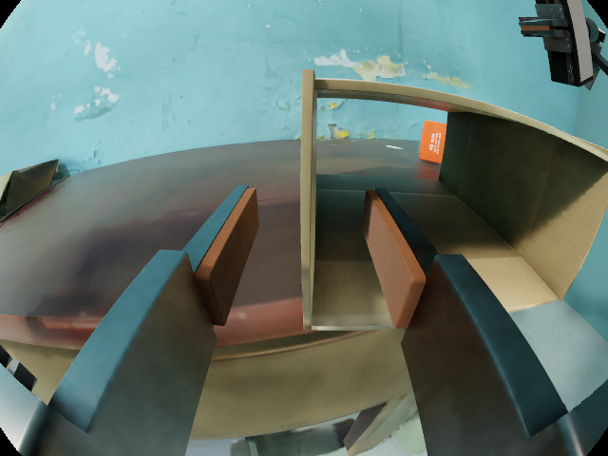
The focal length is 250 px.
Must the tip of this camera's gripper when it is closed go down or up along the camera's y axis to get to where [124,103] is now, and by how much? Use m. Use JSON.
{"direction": "up", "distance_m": 0.231}

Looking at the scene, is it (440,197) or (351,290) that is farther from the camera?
(440,197)

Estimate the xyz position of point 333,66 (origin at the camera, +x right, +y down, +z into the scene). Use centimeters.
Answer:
(5.9, -31.9, 42.0)

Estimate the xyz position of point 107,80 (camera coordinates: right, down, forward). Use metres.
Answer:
(-0.375, -0.282, 0.314)

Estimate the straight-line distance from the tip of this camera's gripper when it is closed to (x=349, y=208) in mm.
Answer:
101

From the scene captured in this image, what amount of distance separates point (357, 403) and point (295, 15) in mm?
605

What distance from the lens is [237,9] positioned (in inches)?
12.73

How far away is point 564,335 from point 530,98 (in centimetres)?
118.4

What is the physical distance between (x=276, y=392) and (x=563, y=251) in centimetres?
21.2

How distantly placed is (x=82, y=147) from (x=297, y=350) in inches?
21.99

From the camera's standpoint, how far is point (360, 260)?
0.13 metres

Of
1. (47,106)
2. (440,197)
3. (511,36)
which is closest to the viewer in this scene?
(440,197)

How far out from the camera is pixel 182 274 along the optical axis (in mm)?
38

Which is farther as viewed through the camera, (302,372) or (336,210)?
(336,210)

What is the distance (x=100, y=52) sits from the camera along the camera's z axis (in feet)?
0.92

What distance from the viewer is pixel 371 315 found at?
0.09 m

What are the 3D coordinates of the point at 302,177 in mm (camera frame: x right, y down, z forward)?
(0, -12, 60)

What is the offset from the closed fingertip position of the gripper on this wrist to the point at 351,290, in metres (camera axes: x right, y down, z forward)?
(0.018, 0.034, 0.021)

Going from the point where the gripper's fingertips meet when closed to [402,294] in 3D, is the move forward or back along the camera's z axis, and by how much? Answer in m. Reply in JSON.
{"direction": "back", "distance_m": 0.040}

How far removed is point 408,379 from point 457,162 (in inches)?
9.08

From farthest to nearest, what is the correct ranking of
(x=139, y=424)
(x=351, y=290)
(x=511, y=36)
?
(x=511, y=36)
(x=351, y=290)
(x=139, y=424)

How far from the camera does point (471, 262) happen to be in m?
0.12

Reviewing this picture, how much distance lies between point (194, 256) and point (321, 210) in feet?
0.45

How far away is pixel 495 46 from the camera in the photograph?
44.4cm

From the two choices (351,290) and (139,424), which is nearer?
(139,424)

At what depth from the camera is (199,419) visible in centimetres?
16.4

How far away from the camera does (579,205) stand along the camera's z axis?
2.87 inches
